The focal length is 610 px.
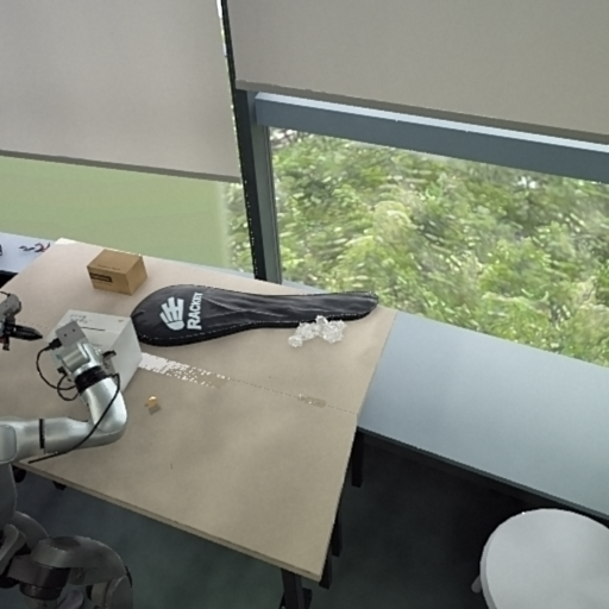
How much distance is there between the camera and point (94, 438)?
1.12m

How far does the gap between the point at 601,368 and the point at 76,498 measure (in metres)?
1.84

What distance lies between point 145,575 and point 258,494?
0.94 metres

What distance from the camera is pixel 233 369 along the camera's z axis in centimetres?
156.0

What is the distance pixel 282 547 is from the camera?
3.894 feet

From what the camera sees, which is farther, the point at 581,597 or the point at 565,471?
the point at 565,471

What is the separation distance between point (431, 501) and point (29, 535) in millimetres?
1284

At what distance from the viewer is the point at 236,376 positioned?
1.54 m

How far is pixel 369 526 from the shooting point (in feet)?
6.80

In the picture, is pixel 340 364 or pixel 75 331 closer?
pixel 75 331

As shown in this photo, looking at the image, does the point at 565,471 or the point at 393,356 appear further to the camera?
the point at 393,356

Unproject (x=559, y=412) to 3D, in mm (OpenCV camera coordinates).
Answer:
(745, 314, 1784)

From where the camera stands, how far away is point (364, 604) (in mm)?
1874

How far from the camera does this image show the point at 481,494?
7.039 feet

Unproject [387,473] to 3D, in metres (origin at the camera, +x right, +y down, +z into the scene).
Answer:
(0.301, 0.617, 2.226)

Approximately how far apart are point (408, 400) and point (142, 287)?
2.861 ft

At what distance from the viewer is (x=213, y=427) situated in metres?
1.42
